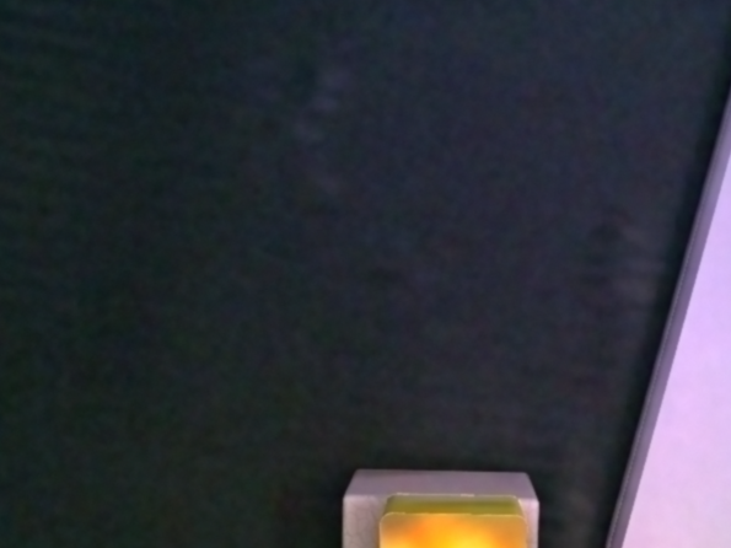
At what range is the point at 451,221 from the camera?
173 millimetres

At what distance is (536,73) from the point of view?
0.17m

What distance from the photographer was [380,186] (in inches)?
6.88

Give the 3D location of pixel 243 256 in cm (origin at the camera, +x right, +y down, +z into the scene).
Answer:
(-2.6, -0.4, 17.8)

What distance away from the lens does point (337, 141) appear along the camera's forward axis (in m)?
0.18

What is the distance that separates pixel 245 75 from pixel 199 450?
82 mm

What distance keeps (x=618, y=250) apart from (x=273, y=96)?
8.1cm

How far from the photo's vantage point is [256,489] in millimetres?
178

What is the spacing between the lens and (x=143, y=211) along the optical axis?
18.0cm

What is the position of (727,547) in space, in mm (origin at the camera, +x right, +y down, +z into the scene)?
(78, 59, 160)

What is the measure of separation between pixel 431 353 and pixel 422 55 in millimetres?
63

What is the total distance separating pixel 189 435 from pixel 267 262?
4.2cm

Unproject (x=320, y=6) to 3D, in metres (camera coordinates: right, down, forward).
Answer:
(-0.009, -0.056, 0.176)

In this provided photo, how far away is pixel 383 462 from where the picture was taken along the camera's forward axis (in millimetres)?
175

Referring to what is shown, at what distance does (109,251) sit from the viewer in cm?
18.1

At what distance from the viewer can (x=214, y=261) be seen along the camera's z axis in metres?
0.18

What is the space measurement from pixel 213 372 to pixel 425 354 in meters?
0.05

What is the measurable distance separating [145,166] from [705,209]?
4.69 inches
